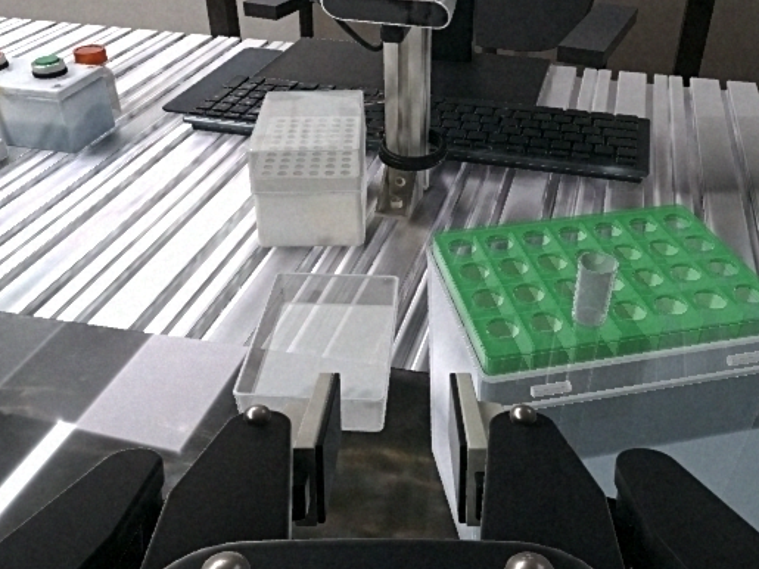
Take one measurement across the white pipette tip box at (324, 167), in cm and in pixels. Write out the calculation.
Real size ≈ 8.9 cm
Edges: (249, 169), (366, 167)
Size in pixels = √((366 − 249)² + (169 − 167)²) = 117 px
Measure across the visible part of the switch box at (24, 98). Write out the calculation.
Real size ≈ 8.9 cm
Edges: (18, 147), (29, 59)
Size in pixels = √((29 − 18)² + (147 − 59)²) = 89 px
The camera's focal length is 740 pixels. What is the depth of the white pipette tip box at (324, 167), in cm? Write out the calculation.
Depth = focal length × real size / size in pixels = 740 × 8.9 / 117 = 56.3 cm
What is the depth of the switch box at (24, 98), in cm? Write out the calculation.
Depth = focal length × real size / size in pixels = 740 × 8.9 / 89 = 74.0 cm
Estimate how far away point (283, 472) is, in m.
0.12
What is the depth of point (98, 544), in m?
0.10
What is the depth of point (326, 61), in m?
0.88
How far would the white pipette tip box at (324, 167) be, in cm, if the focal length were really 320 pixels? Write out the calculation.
Depth = focal length × real size / size in pixels = 320 × 8.9 / 117 = 24.3 cm
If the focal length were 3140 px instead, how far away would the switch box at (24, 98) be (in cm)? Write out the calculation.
Depth = focal length × real size / size in pixels = 3140 × 8.9 / 89 = 314.0 cm
